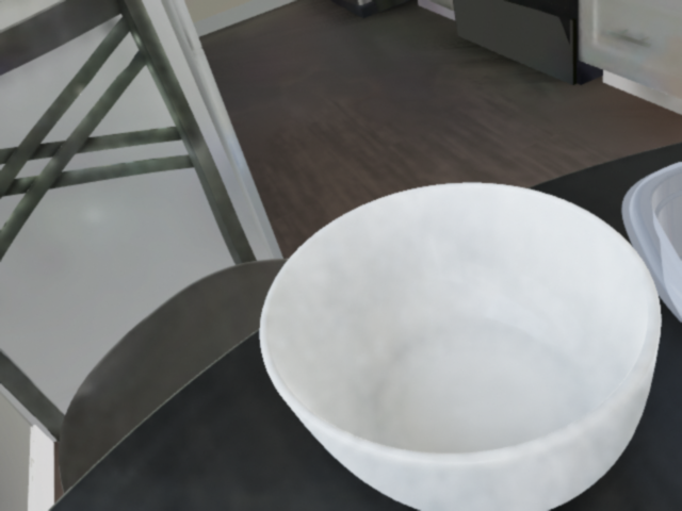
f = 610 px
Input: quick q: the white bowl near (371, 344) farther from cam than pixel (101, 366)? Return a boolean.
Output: False
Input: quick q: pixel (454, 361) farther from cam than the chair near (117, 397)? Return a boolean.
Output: False
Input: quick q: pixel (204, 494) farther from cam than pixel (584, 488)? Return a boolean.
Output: True
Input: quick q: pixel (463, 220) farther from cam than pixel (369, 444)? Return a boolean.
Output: True
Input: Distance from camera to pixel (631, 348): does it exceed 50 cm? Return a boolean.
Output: False
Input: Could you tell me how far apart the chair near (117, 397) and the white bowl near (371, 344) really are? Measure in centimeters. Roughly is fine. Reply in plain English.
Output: Measured point to point, the chair near (117, 397) and the white bowl near (371, 344) are 56 cm apart.
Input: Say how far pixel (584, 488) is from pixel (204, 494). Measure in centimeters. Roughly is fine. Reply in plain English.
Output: The direct distance between pixel (584, 488) and pixel (204, 494) works out to 18 cm.
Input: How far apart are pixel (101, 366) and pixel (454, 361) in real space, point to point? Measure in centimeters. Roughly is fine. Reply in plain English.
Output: Going straight from pixel (101, 366) to pixel (454, 361) covers 66 cm.
